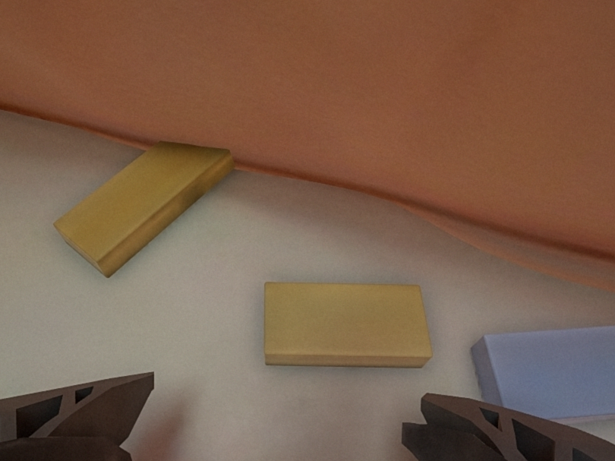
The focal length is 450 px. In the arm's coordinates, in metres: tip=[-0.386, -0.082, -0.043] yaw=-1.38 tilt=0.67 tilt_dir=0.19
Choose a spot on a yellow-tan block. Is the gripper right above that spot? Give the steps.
Yellow-tan block: pixel (353, 314)
Going straight down, the gripper lands at: (281, 436)
Error right in the image ≈ 0.024 m
Error up in the image ≈ 0.038 m
Image right, in the arm's axes = (cos(yaw), sin(yaw)) = (cos(-1.38), sin(-1.38)) = (0.190, -0.982)
Image up, in the arm's axes = (-sin(yaw), cos(yaw)) = (0.982, 0.190)
Move = error right × image right + error up × image up = 0.024 × (0.190, -0.982) + 0.038 × (0.982, 0.190) = (0.042, -0.016) m
Target = tip + move = (-0.386, -0.082) + (0.042, -0.016) = (-0.344, -0.098) m
Length of the move = √(0.042² + (-0.016)²) = 0.045 m
Lined up (within 0.02 m)? 0.045 ≥ 0.02, so no
